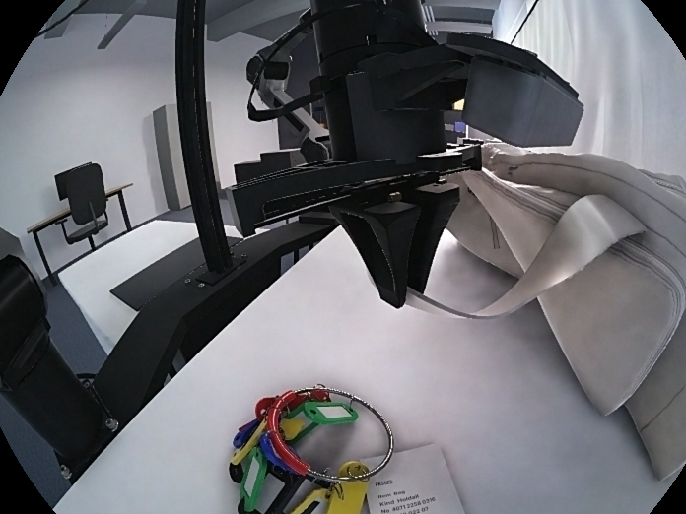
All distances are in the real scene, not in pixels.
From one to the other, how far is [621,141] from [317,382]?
1023mm

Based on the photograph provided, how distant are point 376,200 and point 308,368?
0.160m

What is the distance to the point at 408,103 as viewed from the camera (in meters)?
0.089

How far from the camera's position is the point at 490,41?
0.124ft

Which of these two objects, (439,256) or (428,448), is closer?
(428,448)

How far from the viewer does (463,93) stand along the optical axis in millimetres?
90

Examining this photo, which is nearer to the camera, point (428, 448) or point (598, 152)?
point (428, 448)

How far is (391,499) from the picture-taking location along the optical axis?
11.0 centimetres

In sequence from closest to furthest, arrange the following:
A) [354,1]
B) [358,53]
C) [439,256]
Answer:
[354,1] < [358,53] < [439,256]

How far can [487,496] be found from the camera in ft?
0.329

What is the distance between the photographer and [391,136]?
98 mm

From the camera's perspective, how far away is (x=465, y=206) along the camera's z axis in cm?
33.5

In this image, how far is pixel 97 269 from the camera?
453 mm

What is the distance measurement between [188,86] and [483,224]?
42.4cm

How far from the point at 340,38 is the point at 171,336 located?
31.9cm

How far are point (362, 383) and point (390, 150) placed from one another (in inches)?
6.93

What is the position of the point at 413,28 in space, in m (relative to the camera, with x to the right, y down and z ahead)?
(0.025, -0.084, 0.071)

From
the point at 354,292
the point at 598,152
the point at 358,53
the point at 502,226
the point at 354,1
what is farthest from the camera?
the point at 598,152

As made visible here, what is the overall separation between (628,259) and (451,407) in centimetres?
15.8

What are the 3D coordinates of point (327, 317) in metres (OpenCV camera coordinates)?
(-0.016, 0.064, 0.279)

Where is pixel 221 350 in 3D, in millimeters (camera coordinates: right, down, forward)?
(-121, 91, 236)

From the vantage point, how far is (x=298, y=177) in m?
0.096

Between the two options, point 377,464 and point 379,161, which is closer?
point 379,161
